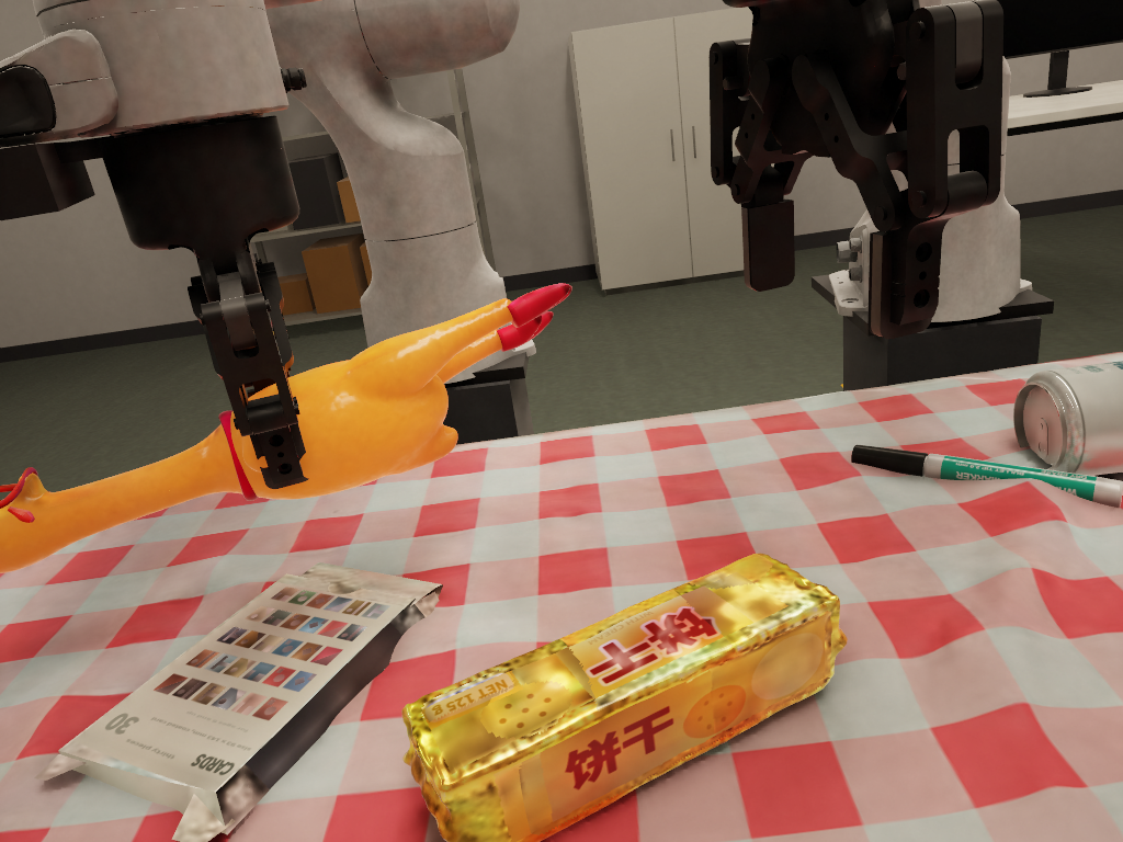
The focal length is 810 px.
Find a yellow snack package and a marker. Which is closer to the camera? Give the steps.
Yellow snack package: pixel (664, 700), depth ≈ 30.2 cm
Marker: pixel (1099, 495), depth ≈ 44.5 cm
Compare the depths: 30.2 < 44.5
Answer: yellow snack package
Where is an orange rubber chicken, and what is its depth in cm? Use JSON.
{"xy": [352, 405], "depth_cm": 39.5}
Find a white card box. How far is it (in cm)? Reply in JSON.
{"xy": [219, 712], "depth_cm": 37.4}
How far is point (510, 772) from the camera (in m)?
0.280
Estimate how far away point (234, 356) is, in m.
0.334
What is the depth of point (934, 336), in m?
0.761
